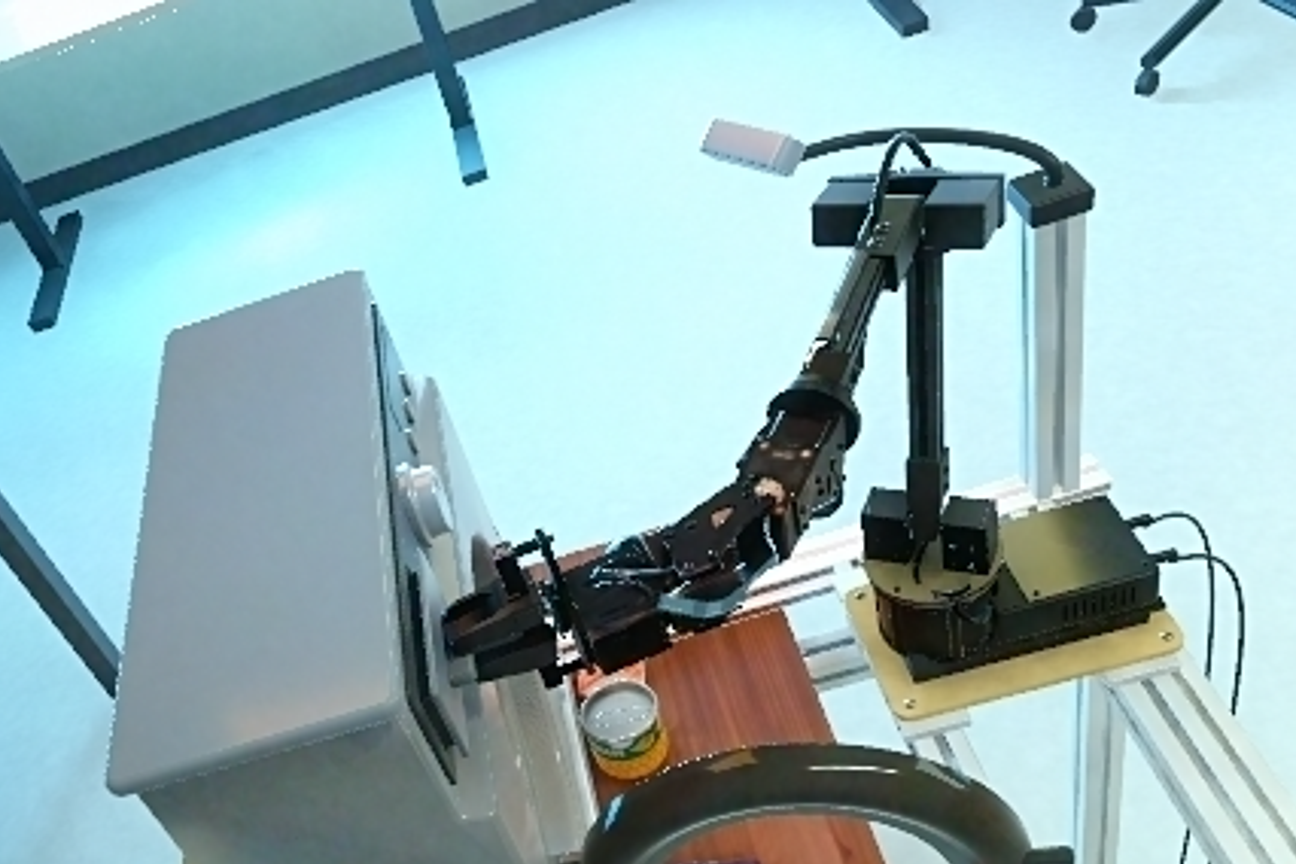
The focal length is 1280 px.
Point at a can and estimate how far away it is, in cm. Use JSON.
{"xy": [652, 737], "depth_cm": 105.8}
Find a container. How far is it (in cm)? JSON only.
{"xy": [622, 722], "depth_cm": 106.9}
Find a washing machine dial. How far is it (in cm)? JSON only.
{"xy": [424, 494], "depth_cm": 71.3}
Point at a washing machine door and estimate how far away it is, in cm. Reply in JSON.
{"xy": [716, 847], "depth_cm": 71.3}
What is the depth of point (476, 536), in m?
0.89
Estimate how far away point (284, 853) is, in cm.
62.4
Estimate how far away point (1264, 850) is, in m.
0.85
